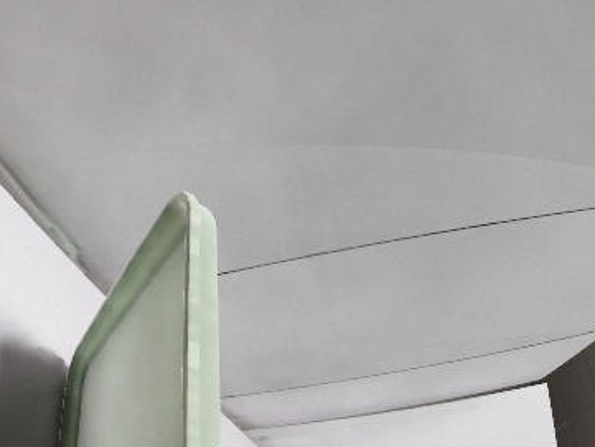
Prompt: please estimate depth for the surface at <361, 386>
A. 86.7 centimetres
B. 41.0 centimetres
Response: A

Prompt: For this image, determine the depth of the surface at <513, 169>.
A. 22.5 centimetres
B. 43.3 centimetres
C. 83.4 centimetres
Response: B

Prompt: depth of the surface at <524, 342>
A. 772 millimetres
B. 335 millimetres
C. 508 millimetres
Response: A

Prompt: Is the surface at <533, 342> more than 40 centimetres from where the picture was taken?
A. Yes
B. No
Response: A

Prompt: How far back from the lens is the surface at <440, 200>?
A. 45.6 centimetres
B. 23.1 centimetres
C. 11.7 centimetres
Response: A

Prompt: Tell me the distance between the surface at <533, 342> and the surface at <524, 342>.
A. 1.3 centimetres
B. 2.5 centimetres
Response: B

